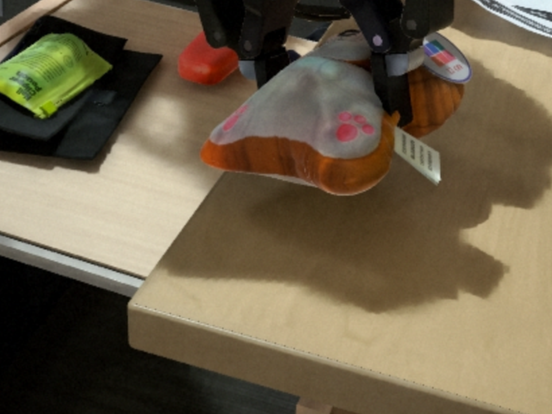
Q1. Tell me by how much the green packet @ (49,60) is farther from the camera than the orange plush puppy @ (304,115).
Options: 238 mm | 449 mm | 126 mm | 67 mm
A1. 238 mm

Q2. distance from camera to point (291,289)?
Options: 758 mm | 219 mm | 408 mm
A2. 408 mm

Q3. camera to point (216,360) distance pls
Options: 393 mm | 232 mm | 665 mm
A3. 393 mm

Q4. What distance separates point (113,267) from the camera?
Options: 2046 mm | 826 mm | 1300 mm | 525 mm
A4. 525 mm

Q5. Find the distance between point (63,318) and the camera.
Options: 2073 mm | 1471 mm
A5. 1471 mm

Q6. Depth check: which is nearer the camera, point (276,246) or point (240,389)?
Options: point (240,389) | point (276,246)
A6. point (276,246)

